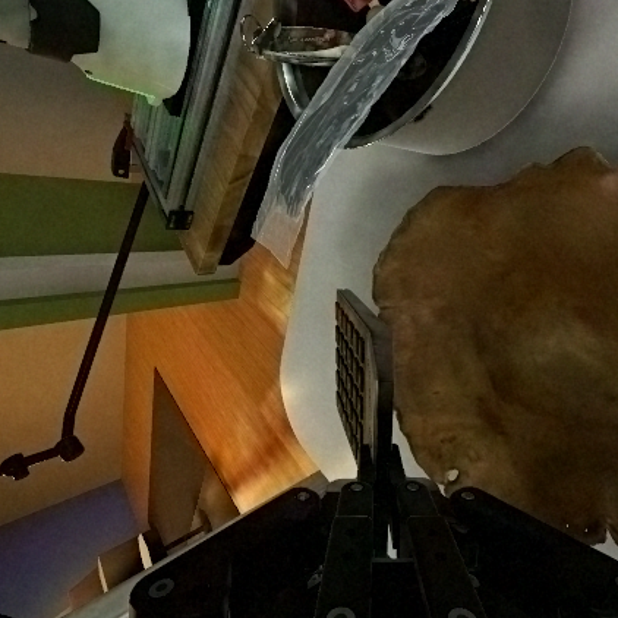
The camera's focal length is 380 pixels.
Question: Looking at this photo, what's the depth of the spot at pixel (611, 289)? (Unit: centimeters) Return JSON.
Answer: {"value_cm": 19.3}

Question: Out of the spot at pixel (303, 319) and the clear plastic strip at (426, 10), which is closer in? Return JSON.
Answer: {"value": "clear plastic strip at (426, 10)"}

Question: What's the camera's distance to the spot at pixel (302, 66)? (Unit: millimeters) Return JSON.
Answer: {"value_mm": 271}

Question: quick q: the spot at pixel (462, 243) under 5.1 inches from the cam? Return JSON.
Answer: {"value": false}

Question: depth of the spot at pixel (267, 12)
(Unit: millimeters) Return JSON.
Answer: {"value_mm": 412}

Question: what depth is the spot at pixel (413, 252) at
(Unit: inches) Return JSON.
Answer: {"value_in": 10.9}

